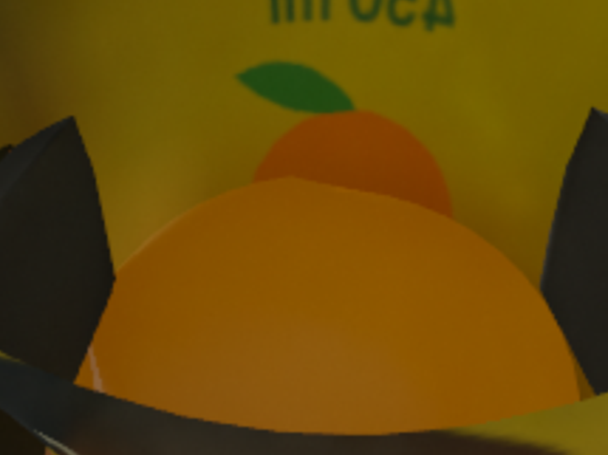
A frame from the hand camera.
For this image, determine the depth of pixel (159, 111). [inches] 3.1 in
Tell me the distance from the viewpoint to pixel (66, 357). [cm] 6.4 cm
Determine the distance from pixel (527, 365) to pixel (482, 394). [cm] 0.7 cm
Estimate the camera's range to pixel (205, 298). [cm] 8.0 cm
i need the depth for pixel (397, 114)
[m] 0.085 m
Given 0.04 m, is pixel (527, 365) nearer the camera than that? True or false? False
